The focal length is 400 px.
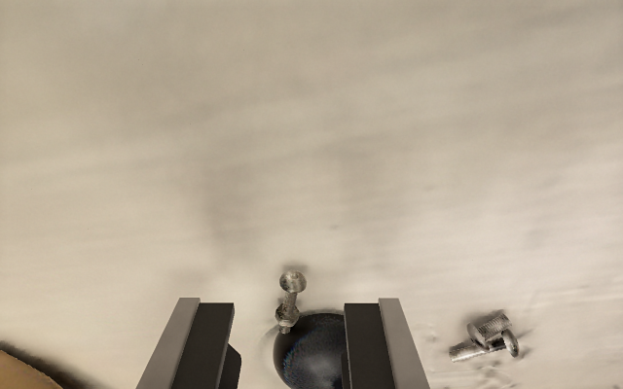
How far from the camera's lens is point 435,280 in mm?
114

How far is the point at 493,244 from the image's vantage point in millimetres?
107

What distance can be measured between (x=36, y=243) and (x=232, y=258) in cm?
5.2

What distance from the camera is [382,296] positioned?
0.117 metres

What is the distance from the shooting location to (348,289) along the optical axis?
0.380ft

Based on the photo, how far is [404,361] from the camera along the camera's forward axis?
73 millimetres

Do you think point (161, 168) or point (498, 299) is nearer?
point (161, 168)

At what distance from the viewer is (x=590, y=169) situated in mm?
96

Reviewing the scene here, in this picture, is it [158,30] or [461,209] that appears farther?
[461,209]

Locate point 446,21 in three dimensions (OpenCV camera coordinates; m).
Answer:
(0.027, -0.034, 0.079)

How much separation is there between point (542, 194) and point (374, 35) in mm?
59

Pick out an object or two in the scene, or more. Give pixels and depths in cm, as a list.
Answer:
- silver bolt (289, 279): 10.6 cm
- silver screw (500, 342): 12.0 cm

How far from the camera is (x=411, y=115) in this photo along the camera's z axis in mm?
89

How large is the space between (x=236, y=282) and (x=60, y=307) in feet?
0.179

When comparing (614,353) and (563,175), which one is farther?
(614,353)

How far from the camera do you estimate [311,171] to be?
0.096m

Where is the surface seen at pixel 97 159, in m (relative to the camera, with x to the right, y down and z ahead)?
(-0.051, -0.008, 0.094)

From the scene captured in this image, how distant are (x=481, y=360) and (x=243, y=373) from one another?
0.080 meters
